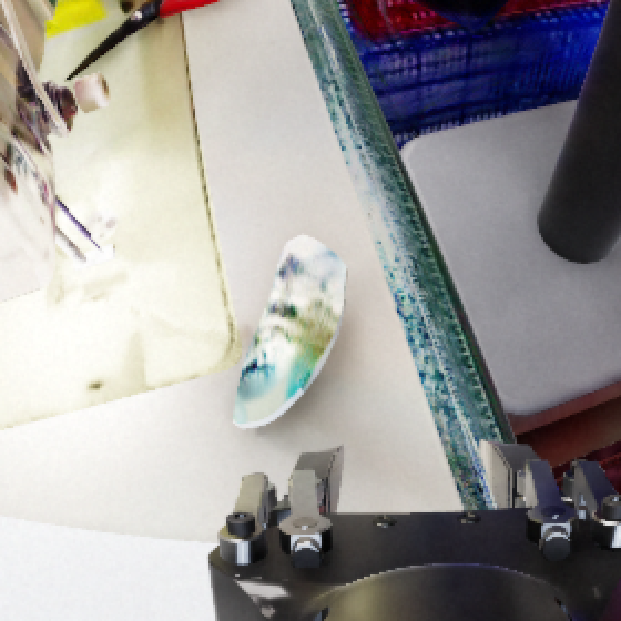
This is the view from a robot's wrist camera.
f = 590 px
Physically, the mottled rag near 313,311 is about 0.09 m in length.
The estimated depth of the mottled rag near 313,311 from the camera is 0.28 m.
